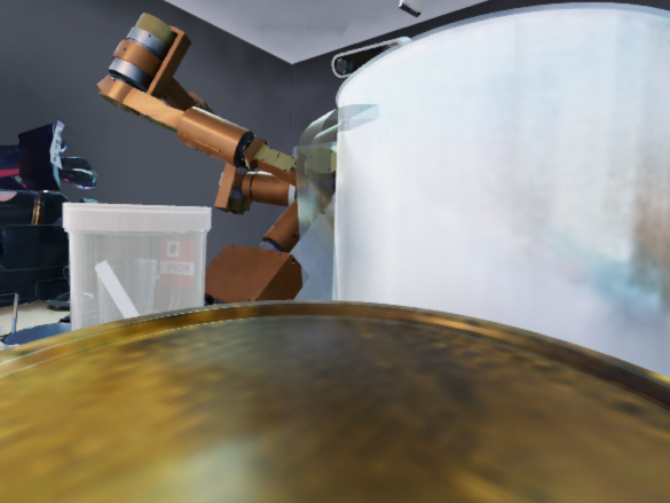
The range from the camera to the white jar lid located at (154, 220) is 23 cm.
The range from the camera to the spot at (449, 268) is 11 cm.
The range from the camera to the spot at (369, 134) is 13 cm.
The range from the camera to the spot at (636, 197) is 9 cm.
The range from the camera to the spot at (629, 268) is 9 cm.
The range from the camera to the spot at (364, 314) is 7 cm.
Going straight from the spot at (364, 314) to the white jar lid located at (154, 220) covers 20 cm.
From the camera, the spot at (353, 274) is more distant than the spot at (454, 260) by 4 cm.
